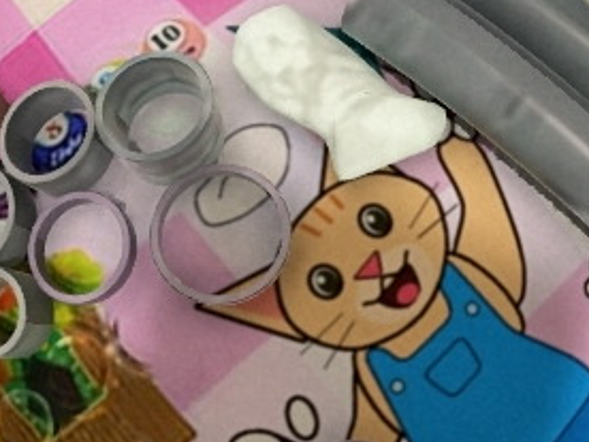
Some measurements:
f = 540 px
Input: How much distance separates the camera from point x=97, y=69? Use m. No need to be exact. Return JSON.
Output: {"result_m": 0.16}
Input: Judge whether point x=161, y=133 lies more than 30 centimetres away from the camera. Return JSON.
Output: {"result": false}
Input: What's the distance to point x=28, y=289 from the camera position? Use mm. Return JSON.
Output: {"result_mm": 128}
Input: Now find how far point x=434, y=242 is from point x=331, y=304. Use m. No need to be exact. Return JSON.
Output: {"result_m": 0.03}
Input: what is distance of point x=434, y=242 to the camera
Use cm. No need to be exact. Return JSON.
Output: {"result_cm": 14}
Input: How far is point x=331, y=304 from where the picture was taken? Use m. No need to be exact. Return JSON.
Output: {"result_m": 0.14}
